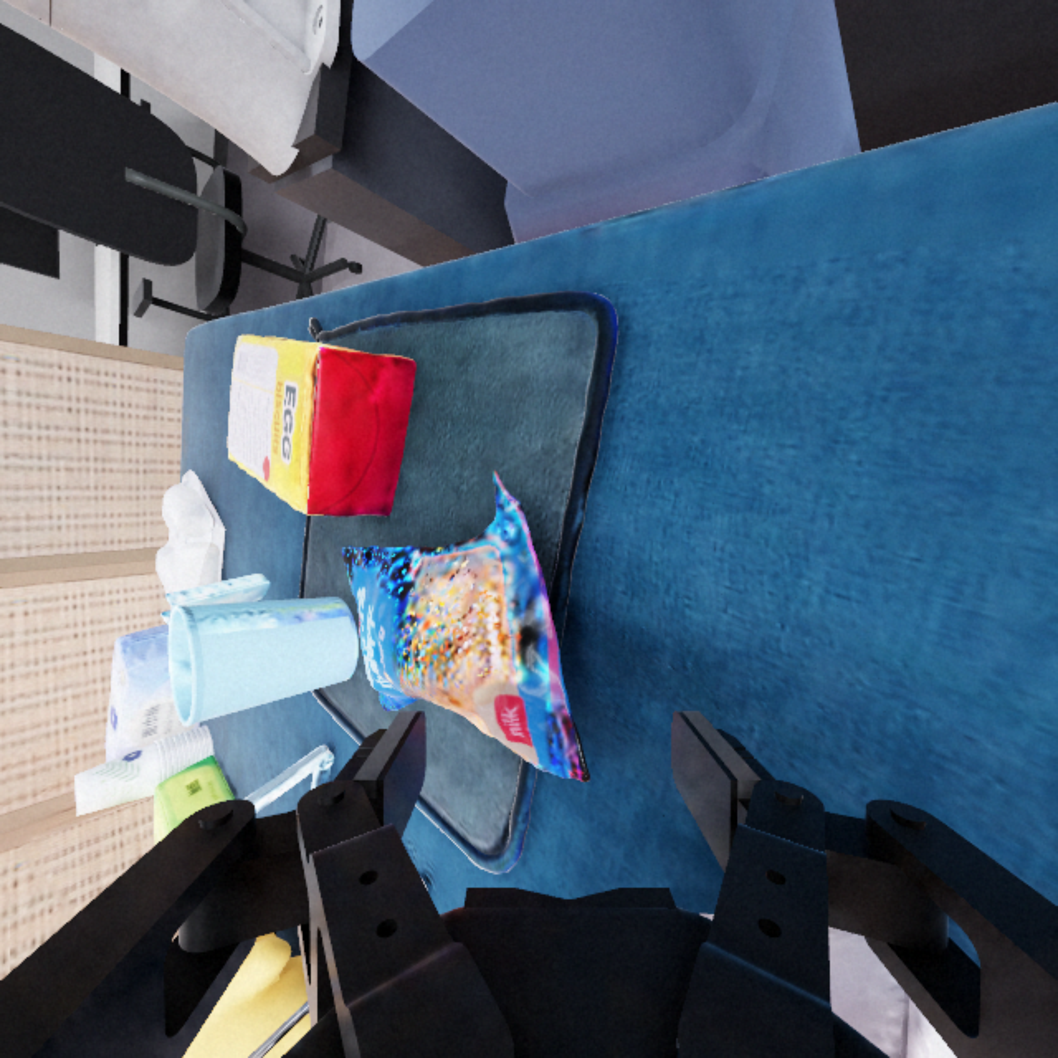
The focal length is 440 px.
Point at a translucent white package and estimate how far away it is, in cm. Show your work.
Position in the image: (202, 562)
Edges: (170, 530), (224, 535)
Apparent size = sqrt((224 - 170)^2 + (535 - 530)^2) = 54 px
Real size ≈ 7.5 cm
Distance = focal length * real size / apparent size = 440 * 7.5 / 54 = 61.1 cm
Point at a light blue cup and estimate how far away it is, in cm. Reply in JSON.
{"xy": [283, 660], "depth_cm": 28.8}
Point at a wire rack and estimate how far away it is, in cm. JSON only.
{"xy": [293, 774], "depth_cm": 35.2}
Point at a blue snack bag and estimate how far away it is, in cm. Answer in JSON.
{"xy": [480, 594], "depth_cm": 18.9}
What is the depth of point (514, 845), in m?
0.221
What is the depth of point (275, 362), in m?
0.276
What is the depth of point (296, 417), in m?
0.253
